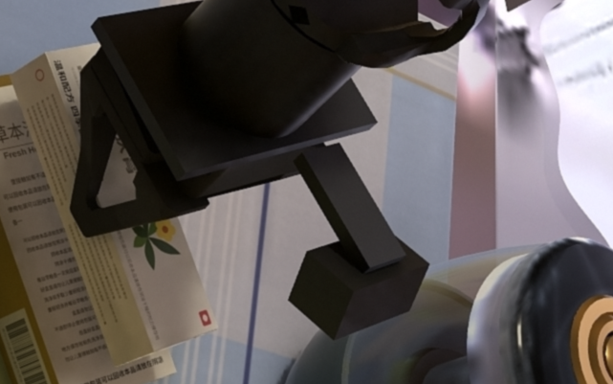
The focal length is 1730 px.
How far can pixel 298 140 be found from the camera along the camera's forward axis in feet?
2.088

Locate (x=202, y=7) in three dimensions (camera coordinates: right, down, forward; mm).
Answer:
(-37, -66, 619)

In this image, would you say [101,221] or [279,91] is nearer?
[279,91]

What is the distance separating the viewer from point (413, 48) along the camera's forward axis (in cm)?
58.3

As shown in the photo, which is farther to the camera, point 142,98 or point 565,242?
point 565,242

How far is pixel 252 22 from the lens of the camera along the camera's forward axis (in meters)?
0.590

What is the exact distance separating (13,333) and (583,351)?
0.770 feet

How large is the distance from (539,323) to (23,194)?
0.219m

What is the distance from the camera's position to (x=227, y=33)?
600 millimetres

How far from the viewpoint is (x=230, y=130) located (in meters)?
0.619

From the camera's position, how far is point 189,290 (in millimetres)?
699

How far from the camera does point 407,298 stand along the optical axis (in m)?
0.627

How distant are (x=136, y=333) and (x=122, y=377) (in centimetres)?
4.7

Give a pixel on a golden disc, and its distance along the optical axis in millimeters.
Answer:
(609, 362), 716 millimeters

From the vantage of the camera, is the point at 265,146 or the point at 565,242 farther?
the point at 565,242

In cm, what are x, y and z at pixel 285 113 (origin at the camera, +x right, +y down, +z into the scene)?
(-0.7, -2.8, 61.5)

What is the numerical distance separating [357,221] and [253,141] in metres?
0.048

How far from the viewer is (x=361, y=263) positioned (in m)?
0.603
